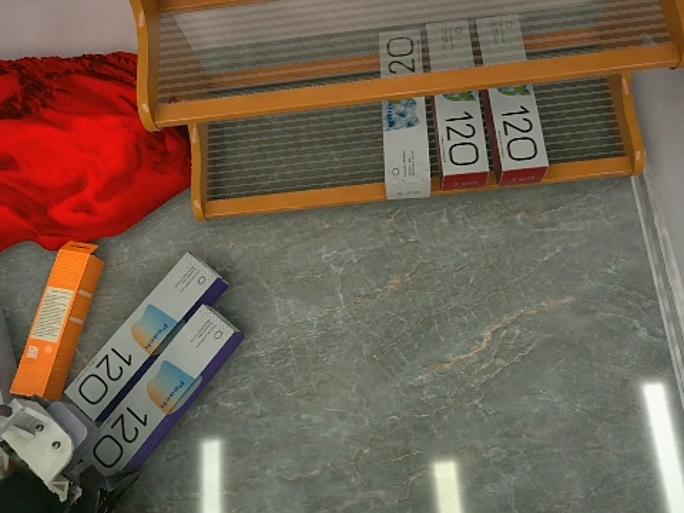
- What's the depth to the orange box located at (x=76, y=265)? In inches, please. Answer in a sentence.
- Its depth is about 24.6 inches.
- Camera-to-point at (x=157, y=20) range? In inches, please. Answer in a sentence.
- That's 21.6 inches.
- Could you estimate how far the point at (x=325, y=492) is from the camera? In inches, please. Tell me briefly.
- Approximately 21.9 inches.
- How far into the scene is the point at (x=60, y=462), counting from the camera? In inches, please. Answer in a sentence.
- Its depth is about 16.5 inches.
